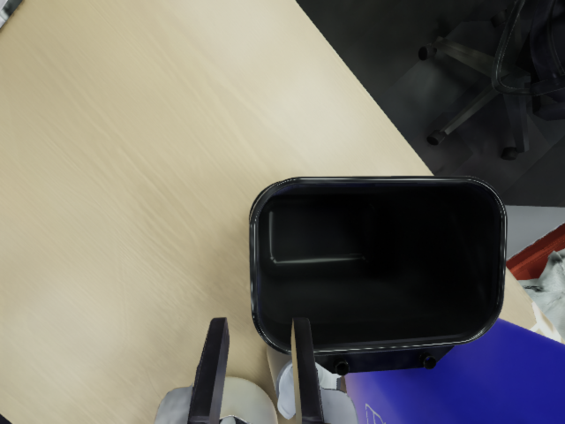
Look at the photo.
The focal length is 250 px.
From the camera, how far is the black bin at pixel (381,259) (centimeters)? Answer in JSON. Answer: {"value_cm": 33.9}
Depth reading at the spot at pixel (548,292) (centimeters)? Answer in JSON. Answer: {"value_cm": 59.5}
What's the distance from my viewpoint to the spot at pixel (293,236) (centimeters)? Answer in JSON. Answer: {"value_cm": 33.4}
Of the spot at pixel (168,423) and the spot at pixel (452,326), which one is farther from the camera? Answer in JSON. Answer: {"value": "spot at pixel (452,326)"}
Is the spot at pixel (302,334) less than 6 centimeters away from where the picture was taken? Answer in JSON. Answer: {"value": false}
